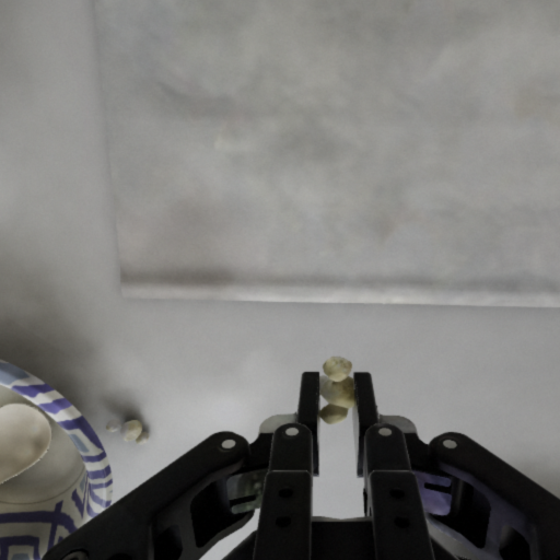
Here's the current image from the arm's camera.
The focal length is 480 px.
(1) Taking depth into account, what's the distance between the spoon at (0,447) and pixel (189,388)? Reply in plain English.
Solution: Straight line: 118mm.
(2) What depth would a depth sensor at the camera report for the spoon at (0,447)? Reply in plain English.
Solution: Approximately 291mm.
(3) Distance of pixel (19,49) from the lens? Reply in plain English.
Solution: I'd estimate 231mm.
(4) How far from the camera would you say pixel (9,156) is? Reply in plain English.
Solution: That's 246mm.
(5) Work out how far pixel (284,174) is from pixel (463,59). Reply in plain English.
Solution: Around 93mm.
